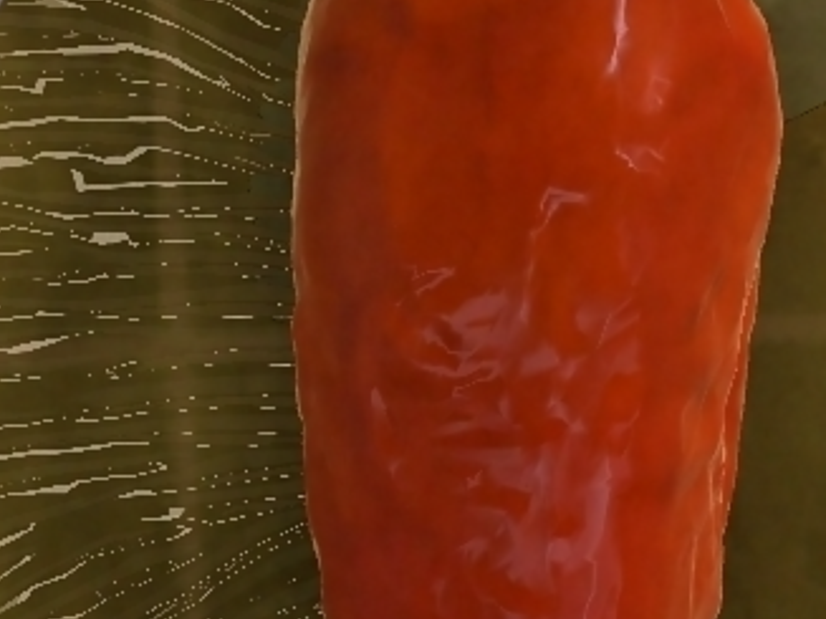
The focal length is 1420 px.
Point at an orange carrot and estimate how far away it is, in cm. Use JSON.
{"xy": [524, 438], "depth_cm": 10.0}
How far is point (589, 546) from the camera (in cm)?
10.1
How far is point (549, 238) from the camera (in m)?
0.096
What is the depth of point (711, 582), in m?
0.113
